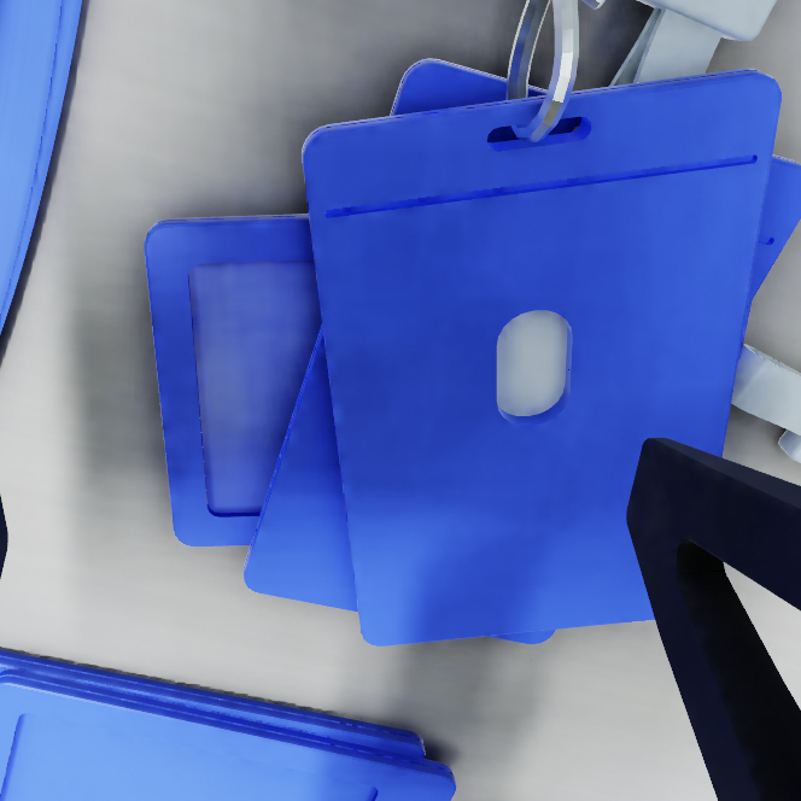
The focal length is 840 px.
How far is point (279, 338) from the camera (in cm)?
15.8
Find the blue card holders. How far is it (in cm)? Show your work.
Location: (530, 339)
Endpoints: (330, 389), (741, 338)
Apparent size = sqrt((741 - 330)**2 + (389 - 338)**2) = 414 px
Physical size ~ 6.9 cm
Depth = focal length * physical size / apparent size = 840 * 6.9 / 414 = 14.0 cm
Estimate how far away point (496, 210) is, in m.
0.13
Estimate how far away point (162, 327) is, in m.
0.15
